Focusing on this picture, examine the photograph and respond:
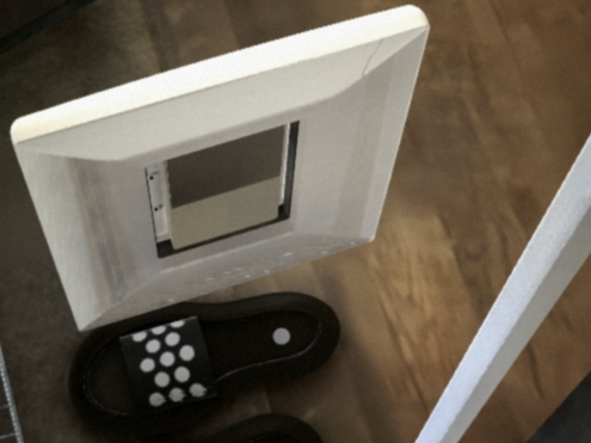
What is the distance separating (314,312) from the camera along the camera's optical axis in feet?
5.249

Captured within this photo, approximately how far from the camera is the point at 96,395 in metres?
1.562

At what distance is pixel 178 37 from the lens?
68.40 inches

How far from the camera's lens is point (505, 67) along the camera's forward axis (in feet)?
5.711

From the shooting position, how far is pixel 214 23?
1.745 metres

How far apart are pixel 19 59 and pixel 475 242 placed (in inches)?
21.91

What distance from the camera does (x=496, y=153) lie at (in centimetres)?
170.3

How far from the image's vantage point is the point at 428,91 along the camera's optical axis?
5.664 feet

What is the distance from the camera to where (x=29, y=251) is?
163.3 centimetres

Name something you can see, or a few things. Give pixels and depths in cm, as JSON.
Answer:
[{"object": "slide sandal", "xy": [248, 337], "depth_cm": 159.1}]

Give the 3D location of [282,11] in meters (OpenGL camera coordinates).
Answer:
(-0.015, 0.245, -1.754)

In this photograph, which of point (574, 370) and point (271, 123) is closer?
point (271, 123)

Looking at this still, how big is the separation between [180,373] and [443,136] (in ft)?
1.363

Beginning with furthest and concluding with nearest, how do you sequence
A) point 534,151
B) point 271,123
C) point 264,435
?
point 534,151 > point 264,435 > point 271,123

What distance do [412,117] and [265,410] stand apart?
1.247ft

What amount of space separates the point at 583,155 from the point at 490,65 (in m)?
1.338

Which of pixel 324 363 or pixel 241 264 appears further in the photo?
pixel 324 363

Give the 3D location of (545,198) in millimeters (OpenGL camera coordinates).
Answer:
(280, 25, -1687)
